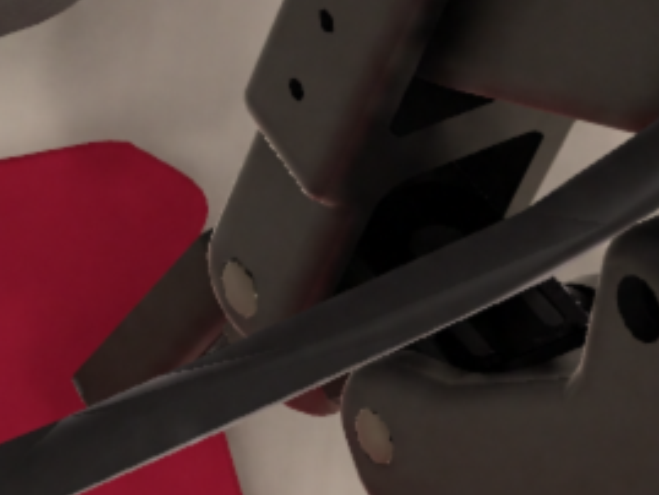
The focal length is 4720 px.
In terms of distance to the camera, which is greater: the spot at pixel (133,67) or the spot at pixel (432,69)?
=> Probably the spot at pixel (133,67).
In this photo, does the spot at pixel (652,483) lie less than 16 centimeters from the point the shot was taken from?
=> no
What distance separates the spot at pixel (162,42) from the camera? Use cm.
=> Its depth is about 49.6 centimeters.
